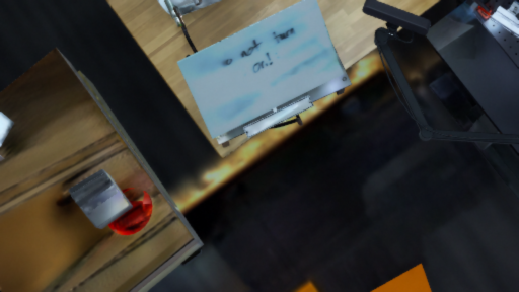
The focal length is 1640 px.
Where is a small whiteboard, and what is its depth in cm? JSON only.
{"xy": [252, 80], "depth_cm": 438.3}
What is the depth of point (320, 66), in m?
4.437
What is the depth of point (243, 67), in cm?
434.3
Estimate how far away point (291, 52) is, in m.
4.369
